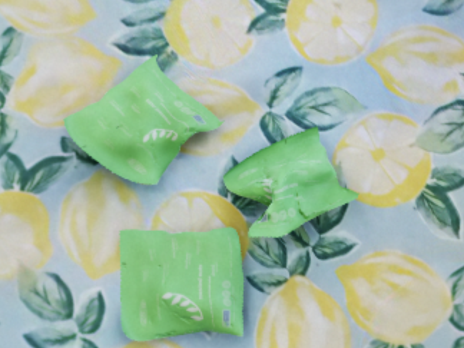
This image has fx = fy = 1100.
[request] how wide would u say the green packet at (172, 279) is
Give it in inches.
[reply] 3.6
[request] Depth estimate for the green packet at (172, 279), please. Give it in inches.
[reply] 31.6
